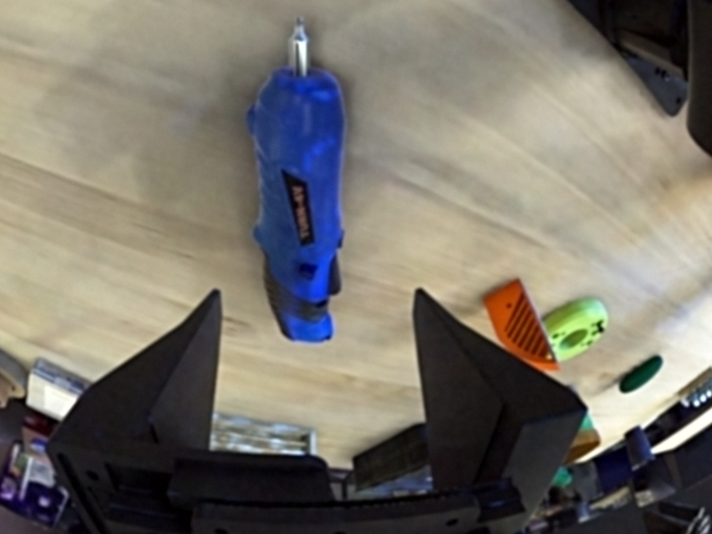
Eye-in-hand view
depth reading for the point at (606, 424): 74.9 cm
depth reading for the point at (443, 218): 27.5 cm
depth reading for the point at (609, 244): 31.7 cm
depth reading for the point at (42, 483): 119.1 cm
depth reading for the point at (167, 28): 16.3 cm
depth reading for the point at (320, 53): 18.6 cm
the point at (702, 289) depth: 41.5 cm
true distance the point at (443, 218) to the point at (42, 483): 198.8 cm
